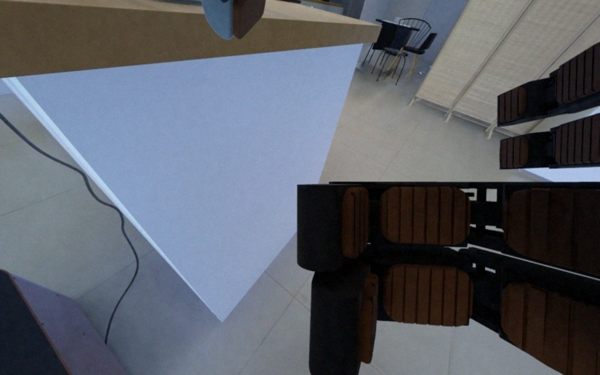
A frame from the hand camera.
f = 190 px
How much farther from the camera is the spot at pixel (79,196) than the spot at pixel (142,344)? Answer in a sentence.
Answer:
The difference in camera distance, the spot at pixel (79,196) minus the spot at pixel (142,344), is 31.5 cm.
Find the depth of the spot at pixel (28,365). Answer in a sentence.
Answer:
The distance from the camera to the spot at pixel (28,365) is 35.9 cm.
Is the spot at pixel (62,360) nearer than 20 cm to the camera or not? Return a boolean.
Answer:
False
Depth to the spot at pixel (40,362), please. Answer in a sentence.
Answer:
Relative to the camera, the spot at pixel (40,362) sits at a depth of 36.3 cm.
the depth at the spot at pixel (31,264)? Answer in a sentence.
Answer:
The depth at the spot at pixel (31,264) is 70.1 cm.
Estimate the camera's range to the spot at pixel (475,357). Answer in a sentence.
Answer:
In this image, the depth of the spot at pixel (475,357) is roughly 72.1 cm.
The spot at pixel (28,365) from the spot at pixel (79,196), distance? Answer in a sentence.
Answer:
The distance of the spot at pixel (28,365) from the spot at pixel (79,196) is about 83.4 cm.
